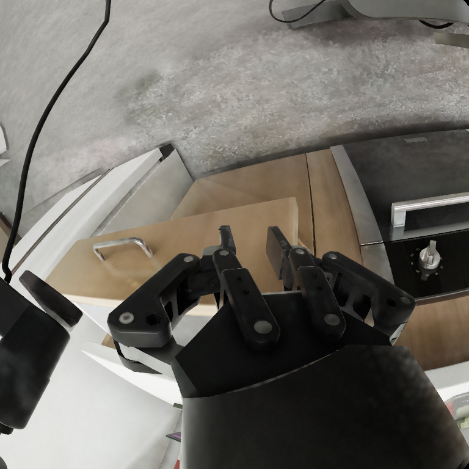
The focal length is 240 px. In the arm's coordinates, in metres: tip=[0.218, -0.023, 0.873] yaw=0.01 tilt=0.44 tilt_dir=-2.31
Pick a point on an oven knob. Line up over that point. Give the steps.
Oven knob: pixel (432, 256)
Spot straight below the gripper: (279, 87)
Offset right in the image ≈ 0.277 m
Offset up in the image ≈ -0.074 m
Image right, in the arm's axes = (cos(yaw), sin(yaw)) = (cos(0.01), sin(0.01)) = (1.000, 0.010)
Image up, in the arm's axes = (-sin(yaw), cos(yaw)) = (-0.010, 1.000)
Move = offset right * image right + offset up * image up = 0.277 * (1.000, 0.010) + (-0.074) * (-0.010, 1.000) = (0.278, -0.071) m
New position = tip + move = (0.218, -0.023) + (0.278, -0.071) = (0.496, -0.094) m
Length of the move = sqrt(0.278^2 + (-0.071)^2) = 0.287 m
Lined up to begin with (within 0.02 m)? 0.287 >= 0.02, so no
